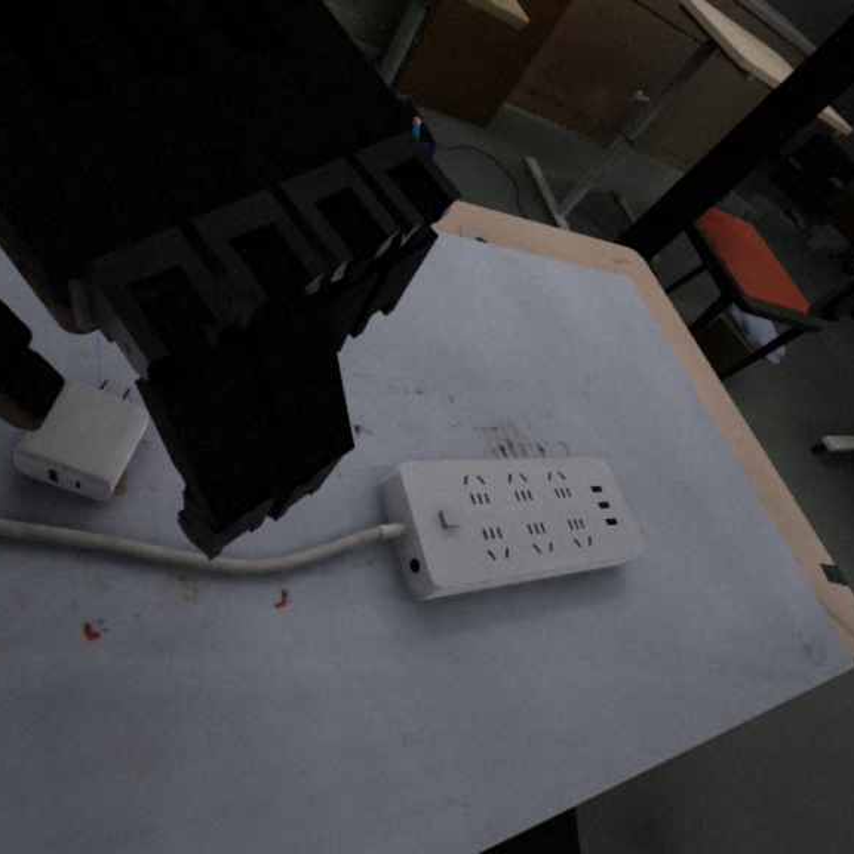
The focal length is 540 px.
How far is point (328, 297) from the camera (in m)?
0.169
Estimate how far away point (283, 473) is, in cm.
19.1
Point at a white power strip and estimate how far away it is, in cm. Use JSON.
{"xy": [524, 533], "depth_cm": 37.9}
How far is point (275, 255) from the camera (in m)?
0.146
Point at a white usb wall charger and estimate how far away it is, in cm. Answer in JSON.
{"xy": [98, 420], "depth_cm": 28.4}
